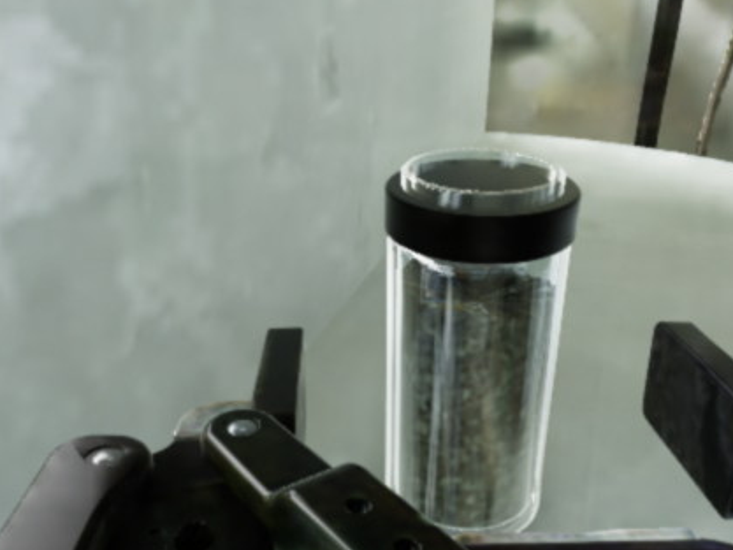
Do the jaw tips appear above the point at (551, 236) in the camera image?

No.

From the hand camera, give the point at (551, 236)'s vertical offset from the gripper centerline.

About 2.4 centimetres up.

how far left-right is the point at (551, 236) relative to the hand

For the point at (551, 236): 1.7 centimetres to the right.

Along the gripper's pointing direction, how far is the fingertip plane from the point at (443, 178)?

Estimated 3.2 centimetres.

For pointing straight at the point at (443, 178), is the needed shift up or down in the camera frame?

Head up to aim at the point at (443, 178).

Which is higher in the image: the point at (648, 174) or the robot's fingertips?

The point at (648, 174) is higher in the image.

